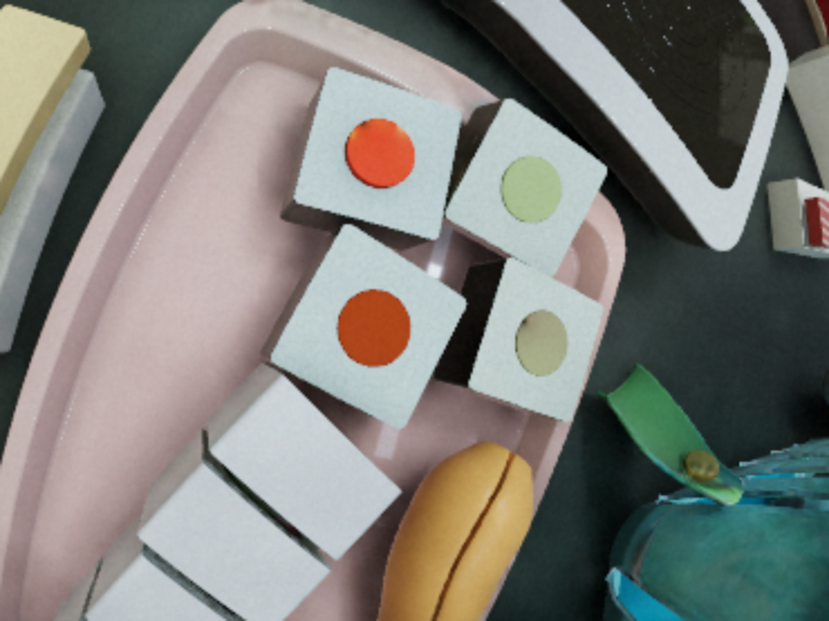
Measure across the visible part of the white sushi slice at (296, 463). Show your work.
Actual size ≈ 2.1 cm
Edges: (262, 499), (333, 426)
Size in the image = √((333 − 262)² + (499 − 426)²) = 102 px
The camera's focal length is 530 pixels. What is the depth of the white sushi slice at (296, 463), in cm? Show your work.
Distance = focal length × actual size ÷ size in the image = 530 × 2.1 ÷ 102 = 10.9 cm
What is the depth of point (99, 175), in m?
0.116
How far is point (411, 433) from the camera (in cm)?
15.3
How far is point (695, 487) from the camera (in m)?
0.156
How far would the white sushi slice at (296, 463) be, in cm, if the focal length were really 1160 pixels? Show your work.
Distance = focal length × actual size ÷ size in the image = 1160 × 2.1 ÷ 102 = 23.9 cm
